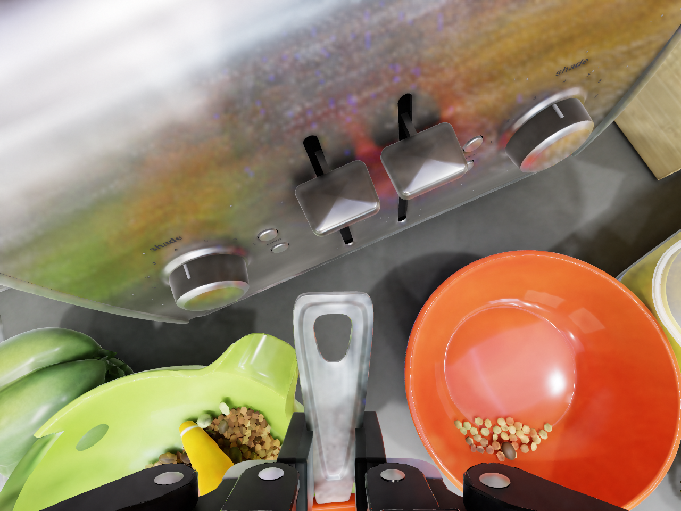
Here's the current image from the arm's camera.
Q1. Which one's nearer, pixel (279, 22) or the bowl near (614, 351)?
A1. pixel (279, 22)

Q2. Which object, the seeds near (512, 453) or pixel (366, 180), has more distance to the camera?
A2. seeds near (512, 453)

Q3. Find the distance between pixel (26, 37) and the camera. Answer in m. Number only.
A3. 0.077

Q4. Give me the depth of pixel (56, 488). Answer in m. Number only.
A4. 0.196

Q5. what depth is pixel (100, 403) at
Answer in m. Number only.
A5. 0.192

